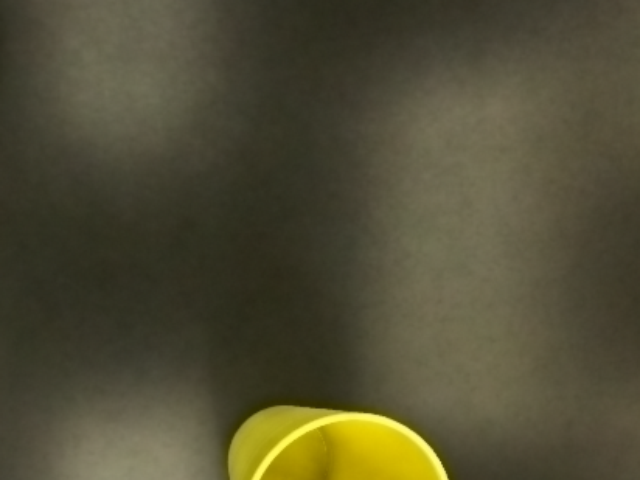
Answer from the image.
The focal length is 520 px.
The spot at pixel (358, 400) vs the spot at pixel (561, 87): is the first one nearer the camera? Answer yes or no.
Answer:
yes
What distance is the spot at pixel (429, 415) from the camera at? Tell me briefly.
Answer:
Roughly 0.280m from the viewpoint.
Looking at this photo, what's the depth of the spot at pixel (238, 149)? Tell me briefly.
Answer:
It's roughly 0.262m from the lens.
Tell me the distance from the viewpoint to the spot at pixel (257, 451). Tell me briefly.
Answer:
The camera is 0.179m from the spot at pixel (257, 451).
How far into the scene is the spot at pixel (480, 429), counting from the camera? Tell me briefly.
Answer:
The spot at pixel (480, 429) sits about 0.289m away.
